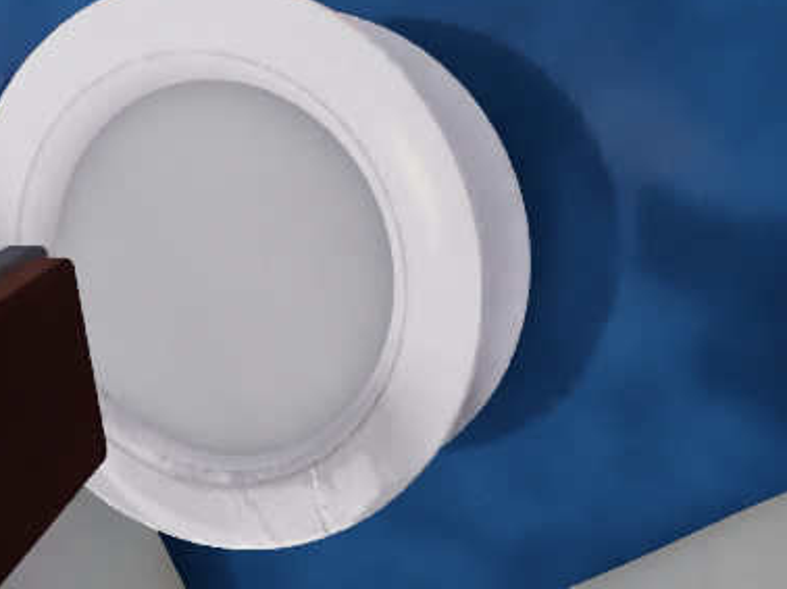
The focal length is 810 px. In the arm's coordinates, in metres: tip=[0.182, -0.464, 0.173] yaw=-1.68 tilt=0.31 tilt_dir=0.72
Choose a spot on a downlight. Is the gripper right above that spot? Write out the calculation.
Downlight: at (344, 242)
Spot straight below the gripper: (636, 225)
Error right in the picture: about -0.055 m
Error up in the picture: about 0.001 m
Picture right, in the arm's axes = (cos(yaw), sin(yaw)) = (cos(-1.68), sin(-1.68)) = (-0.109, -0.994)
Picture up, in the arm's axes = (-sin(yaw), cos(yaw)) = (0.994, -0.109)
Move = error right * picture right + error up * picture up = -0.055 * (-0.109, -0.994) + 0.001 * (0.994, -0.109) = (0.007, 0.055) m
New position = tip + move = (0.182, -0.464) + (0.007, 0.055) = (0.189, -0.409) m
Distance to move = sqrt(0.007^2 + 0.055^2) = 0.055 m
Lined up (within 0.02 m)? 0.055 >= 0.02, so no
